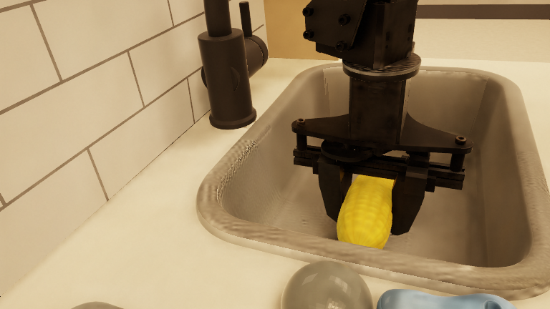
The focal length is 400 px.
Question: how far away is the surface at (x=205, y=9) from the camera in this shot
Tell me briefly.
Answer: It's about 0.260m away.

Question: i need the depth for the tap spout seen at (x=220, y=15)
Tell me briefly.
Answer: The depth is 0.259m.

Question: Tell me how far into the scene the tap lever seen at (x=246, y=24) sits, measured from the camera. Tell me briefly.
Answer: Roughly 0.303m.

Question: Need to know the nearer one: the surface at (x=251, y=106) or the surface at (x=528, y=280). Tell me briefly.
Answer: The surface at (x=528, y=280) is nearer the lens.

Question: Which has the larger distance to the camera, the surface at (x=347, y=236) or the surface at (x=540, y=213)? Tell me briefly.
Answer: The more distant is the surface at (x=347, y=236).

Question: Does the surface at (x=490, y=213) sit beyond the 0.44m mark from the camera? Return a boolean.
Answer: False

